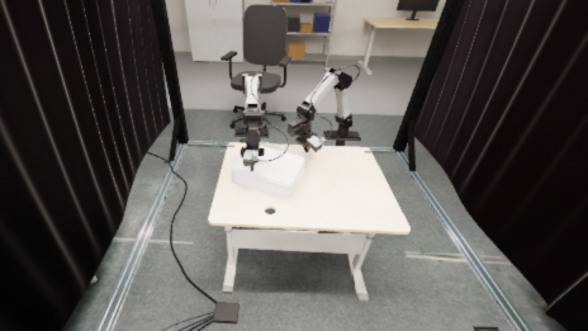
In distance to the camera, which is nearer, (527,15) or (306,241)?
(306,241)

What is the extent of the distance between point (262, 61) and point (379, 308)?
7.848 feet

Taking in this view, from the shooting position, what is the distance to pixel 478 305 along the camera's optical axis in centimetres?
156.6

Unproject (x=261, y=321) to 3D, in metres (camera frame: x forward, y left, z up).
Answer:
(1.329, 0.177, -0.772)

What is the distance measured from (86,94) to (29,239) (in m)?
0.728

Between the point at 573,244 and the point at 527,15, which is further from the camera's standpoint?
the point at 527,15

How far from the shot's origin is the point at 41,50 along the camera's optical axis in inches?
36.45

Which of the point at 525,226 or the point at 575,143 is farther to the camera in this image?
the point at 525,226

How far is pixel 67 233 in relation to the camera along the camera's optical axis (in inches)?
45.79

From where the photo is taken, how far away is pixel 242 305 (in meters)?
1.376

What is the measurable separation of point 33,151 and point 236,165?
82.3 cm

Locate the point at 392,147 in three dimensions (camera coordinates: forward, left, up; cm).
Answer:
(272.0, -90.1, 17.5)

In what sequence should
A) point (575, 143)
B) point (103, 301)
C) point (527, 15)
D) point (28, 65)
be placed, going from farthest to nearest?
point (527, 15) → point (575, 143) → point (103, 301) → point (28, 65)

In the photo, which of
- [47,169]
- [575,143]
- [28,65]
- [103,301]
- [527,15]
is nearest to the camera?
[28,65]

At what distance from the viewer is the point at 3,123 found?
79.8 cm

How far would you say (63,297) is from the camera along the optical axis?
3.653 ft

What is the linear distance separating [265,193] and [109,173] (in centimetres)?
104.6

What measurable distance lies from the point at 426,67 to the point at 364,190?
144.6cm

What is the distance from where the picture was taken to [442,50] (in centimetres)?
212.7

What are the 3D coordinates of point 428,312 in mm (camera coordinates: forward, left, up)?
(1493, -664, -749)

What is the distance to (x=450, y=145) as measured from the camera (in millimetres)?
2450

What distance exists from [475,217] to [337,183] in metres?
1.297

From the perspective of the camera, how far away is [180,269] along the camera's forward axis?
1.477m
